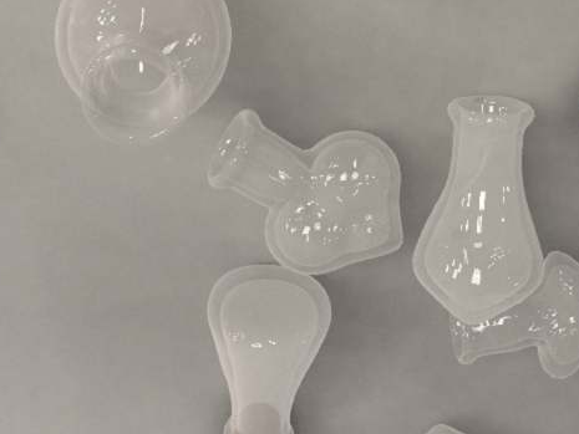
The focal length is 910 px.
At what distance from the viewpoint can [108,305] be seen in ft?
0.407

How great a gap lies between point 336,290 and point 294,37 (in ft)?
0.122

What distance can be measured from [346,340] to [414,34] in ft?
0.151

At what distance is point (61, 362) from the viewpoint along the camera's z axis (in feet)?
0.422

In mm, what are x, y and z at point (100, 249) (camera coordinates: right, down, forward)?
(-25, 4, 119)

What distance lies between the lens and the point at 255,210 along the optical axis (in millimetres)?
118

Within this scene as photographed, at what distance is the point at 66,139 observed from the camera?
4.37 inches

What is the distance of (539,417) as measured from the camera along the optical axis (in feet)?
0.464

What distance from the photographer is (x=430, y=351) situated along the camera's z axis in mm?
133

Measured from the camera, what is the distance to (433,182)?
0.118 m

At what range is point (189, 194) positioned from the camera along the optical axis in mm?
116

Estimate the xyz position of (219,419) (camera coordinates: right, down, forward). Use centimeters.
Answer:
(-1.1, 3.1, 13.7)

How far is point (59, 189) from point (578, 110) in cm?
6.6

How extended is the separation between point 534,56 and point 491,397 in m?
0.055
